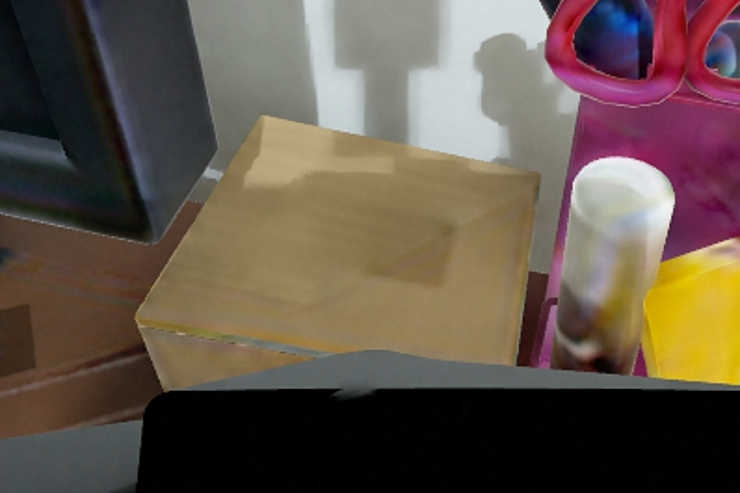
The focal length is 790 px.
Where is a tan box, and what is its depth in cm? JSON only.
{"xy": [376, 220], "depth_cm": 20.0}
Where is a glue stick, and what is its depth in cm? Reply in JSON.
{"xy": [599, 272], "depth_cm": 15.7}
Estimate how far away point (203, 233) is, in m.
0.195
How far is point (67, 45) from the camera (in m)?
0.126
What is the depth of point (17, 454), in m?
0.026
